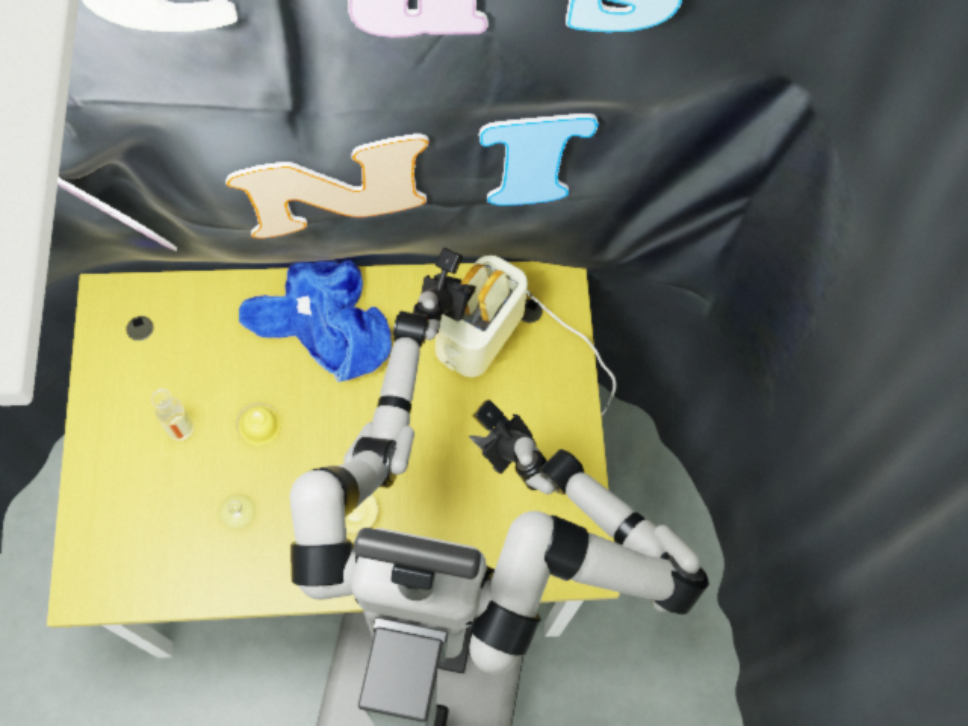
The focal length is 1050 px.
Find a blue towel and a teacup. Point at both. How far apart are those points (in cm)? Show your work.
Blue towel: at (348, 347), depth ≈ 230.4 cm
Teacup: at (257, 424), depth ≈ 224.1 cm
Gap across the image ≈ 24.8 cm
Depth gap = 230.4 - 224.1 = 6.3 cm
Straight-line distance = √(gap across the image² + depth gap²) = √(24.8² + 6.3²) = 25.6 cm
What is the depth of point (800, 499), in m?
2.371
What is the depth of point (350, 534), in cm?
221.2
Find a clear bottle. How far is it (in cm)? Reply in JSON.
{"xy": [180, 421], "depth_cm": 218.8}
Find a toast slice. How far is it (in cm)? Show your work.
Location: (489, 300)
Edges: (481, 312), (505, 275)
Size in pixels = √((505 - 481)² + (312 - 275)²) = 44 px
Physical size ≈ 9.7 cm
Depth = focal length · physical size / size in pixels = 1050 · 9.7 / 44 = 231.5 cm
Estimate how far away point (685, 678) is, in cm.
284.6
